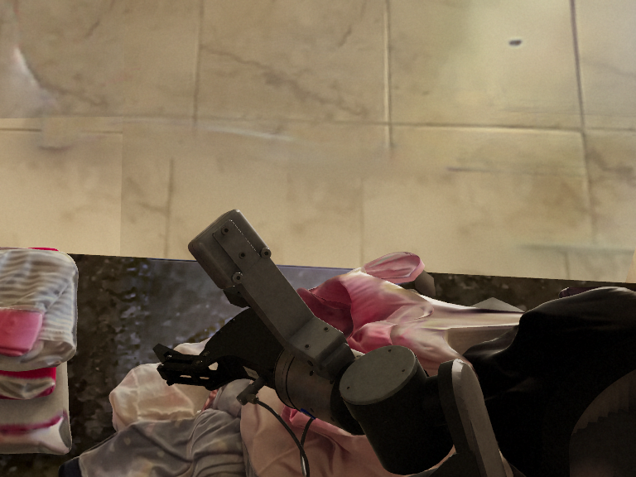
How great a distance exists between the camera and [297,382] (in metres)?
1.306

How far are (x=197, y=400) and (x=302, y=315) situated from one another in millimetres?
468

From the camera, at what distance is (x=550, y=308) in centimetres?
165.8

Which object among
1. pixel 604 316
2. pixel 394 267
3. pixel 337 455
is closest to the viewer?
pixel 337 455

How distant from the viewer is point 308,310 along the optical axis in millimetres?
1293

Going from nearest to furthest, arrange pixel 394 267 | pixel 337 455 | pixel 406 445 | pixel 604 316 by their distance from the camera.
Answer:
pixel 406 445 < pixel 337 455 < pixel 604 316 < pixel 394 267

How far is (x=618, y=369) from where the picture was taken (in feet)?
5.518

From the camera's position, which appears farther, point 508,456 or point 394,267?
point 394,267

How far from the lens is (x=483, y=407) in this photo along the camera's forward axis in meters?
1.242

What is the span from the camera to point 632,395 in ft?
5.774

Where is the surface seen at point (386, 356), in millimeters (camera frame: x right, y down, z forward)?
(48, 83, 1249)

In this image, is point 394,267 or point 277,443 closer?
point 277,443

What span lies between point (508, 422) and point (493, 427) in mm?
13

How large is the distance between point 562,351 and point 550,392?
0.046 meters

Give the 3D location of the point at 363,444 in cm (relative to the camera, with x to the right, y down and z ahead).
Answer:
(3.9, 18.0, 155.2)

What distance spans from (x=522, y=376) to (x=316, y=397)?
36.6 cm

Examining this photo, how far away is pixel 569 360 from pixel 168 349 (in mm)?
397

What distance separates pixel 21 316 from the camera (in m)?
1.738

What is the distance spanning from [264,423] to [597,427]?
1.105 feet

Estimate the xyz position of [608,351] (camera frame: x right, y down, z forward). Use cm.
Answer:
(26.9, 10.5, 164.9)

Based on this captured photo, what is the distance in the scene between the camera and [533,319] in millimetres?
1643

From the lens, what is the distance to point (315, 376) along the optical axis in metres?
1.290

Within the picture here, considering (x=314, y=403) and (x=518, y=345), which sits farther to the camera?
(x=518, y=345)
